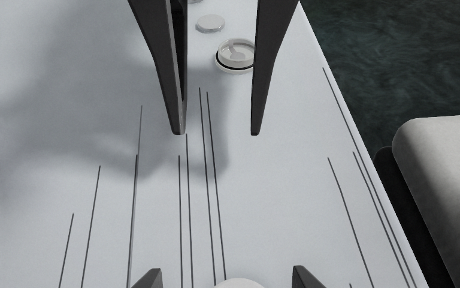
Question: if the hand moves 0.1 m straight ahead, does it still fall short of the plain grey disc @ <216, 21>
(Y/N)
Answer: Y

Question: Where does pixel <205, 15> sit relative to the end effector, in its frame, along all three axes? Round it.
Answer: left 0.02 m / up 0.06 m / forward 0.20 m

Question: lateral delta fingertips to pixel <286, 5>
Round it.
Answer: right 0.02 m

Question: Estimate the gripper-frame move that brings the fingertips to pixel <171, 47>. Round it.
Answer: left 0.02 m / up 0.06 m / forward 0.06 m

